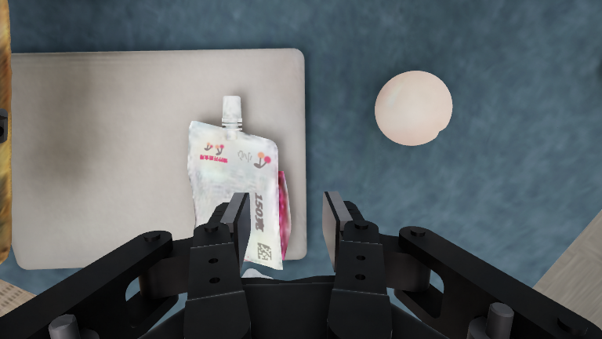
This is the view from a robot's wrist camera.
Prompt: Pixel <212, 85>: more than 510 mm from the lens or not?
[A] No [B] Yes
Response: [A]

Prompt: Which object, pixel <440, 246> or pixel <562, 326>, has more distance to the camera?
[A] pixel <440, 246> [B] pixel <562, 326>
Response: [A]

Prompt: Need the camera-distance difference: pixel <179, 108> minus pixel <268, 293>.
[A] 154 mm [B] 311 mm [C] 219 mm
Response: [C]

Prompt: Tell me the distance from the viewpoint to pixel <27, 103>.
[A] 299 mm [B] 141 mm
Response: [A]

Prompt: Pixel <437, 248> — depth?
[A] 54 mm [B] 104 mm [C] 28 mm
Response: [B]

